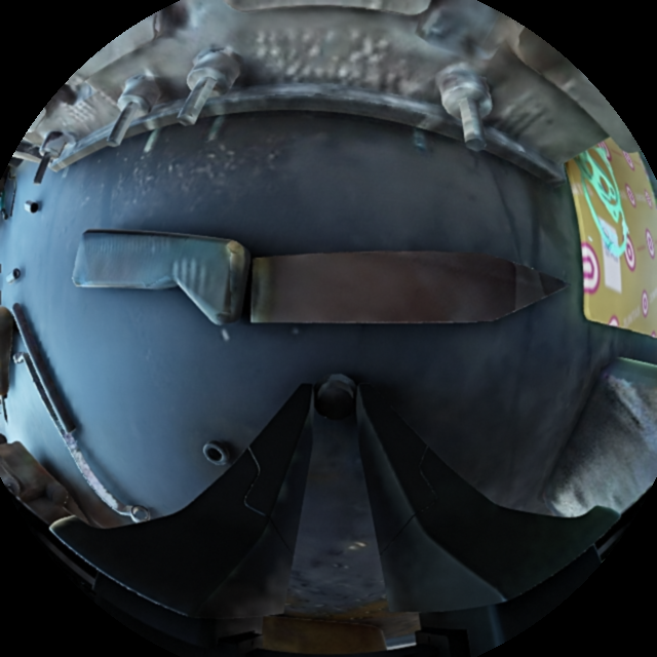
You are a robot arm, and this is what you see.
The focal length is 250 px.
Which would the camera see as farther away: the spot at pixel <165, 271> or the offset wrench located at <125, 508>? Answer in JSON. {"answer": "offset wrench located at <125, 508>"}
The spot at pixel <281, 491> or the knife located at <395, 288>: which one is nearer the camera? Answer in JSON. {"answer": "spot at pixel <281, 491>"}
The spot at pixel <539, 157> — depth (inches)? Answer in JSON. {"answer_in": 2.5}
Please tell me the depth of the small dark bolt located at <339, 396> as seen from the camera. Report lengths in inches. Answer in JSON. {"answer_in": 3.0}
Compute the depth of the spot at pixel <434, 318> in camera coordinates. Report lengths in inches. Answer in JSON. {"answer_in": 3.2}
